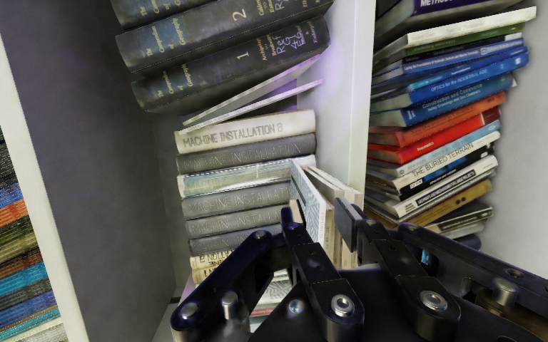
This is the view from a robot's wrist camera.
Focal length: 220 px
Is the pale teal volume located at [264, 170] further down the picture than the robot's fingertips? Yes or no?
No.
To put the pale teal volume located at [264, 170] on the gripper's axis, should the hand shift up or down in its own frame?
down
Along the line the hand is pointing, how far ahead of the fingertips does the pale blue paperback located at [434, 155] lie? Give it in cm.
27.9
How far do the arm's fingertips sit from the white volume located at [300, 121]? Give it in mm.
257
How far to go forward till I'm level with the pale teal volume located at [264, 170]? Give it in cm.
23.4
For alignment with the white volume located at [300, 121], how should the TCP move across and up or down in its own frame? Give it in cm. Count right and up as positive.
(1.8, 5.8)
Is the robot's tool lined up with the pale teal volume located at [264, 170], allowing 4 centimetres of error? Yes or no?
No.
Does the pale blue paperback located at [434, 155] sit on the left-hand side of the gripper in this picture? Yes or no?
No.
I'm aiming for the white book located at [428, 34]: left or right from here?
right
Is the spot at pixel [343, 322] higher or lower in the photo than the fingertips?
Lower.
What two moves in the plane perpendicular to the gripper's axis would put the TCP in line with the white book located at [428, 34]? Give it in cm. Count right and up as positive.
(23.3, 20.1)
